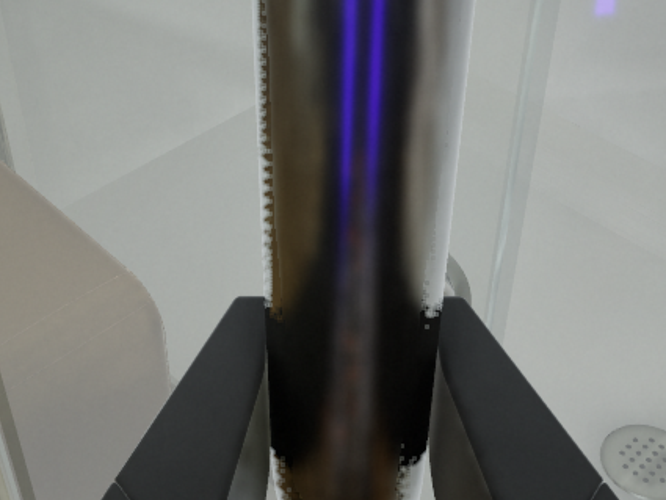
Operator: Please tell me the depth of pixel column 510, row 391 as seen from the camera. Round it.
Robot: Approx. 4 inches
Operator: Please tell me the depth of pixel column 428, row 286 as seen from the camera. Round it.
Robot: Approx. 4 inches
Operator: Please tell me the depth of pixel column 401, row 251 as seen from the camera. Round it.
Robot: Approx. 4 inches
